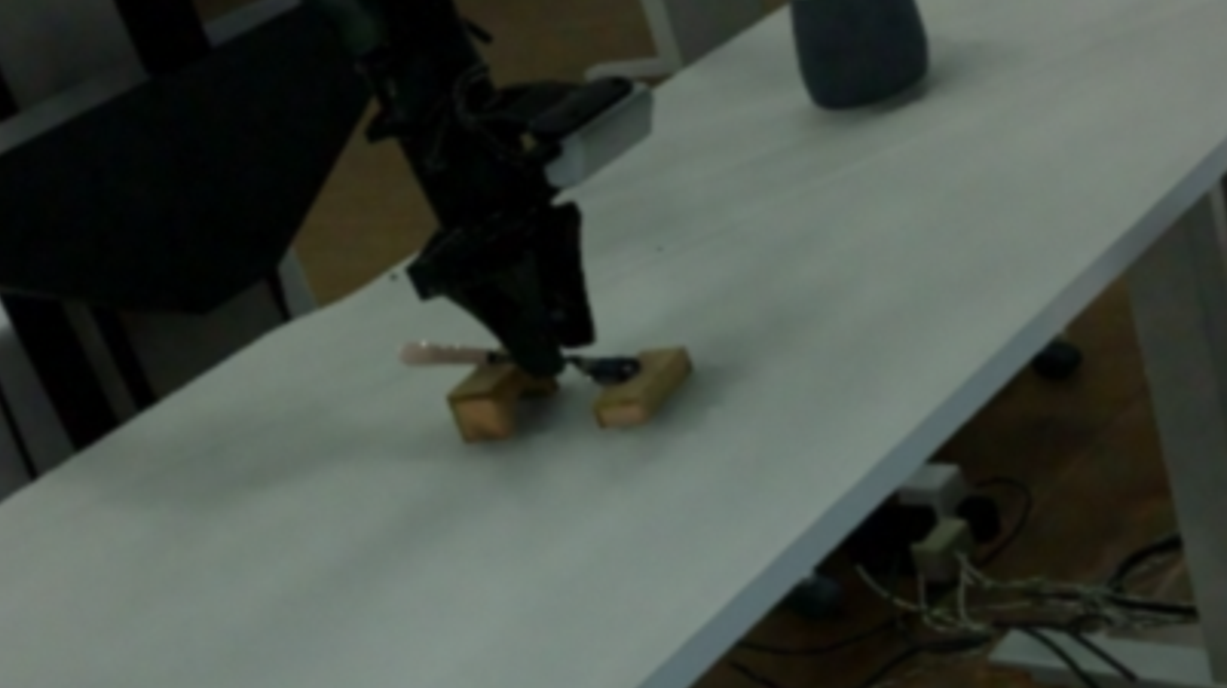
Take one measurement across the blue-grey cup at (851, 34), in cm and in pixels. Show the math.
Real size ≈ 9.1 cm
Edge pixels: (795, 53), (920, 12)
Size in pixels = √((920 − 795)² + (53 − 12)²) = 132 px
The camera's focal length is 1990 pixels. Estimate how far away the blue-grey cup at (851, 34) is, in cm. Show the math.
Depth = focal length × real size ÷ size in pixels = 1990 × 9.1 ÷ 132 = 137.2 cm
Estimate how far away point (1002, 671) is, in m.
2.07
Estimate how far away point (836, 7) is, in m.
1.36
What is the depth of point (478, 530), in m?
0.98
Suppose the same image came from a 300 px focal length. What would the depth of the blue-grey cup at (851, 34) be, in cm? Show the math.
Depth = focal length × real size ÷ size in pixels = 300 × 9.1 ÷ 132 = 20.7 cm
